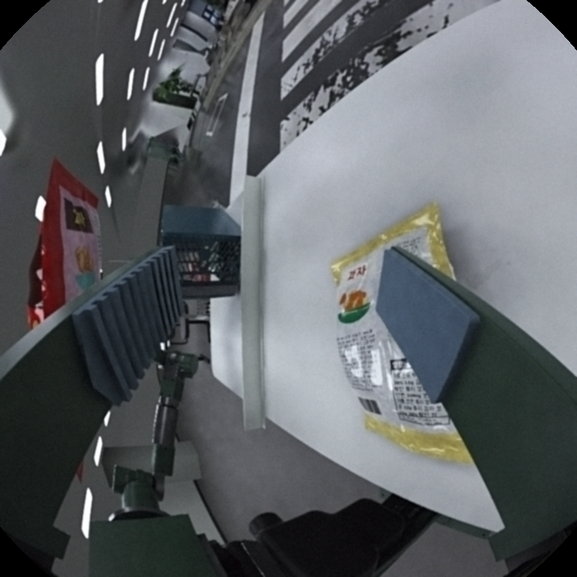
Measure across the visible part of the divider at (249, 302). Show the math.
Physical size ≈ 4.9 cm
Endpoints: (240, 302), (262, 302)
Apparent size = 262 − 240 = 22 px
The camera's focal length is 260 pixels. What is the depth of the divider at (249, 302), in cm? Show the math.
Depth = focal length × physical size / apparent size = 260 × 4.9 / 22 = 57.9 cm
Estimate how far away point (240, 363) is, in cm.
66.5
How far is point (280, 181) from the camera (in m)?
0.51
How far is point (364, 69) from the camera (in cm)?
120.9
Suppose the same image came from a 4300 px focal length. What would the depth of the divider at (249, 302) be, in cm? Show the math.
Depth = focal length × physical size / apparent size = 4300 × 4.9 / 22 = 957.7 cm
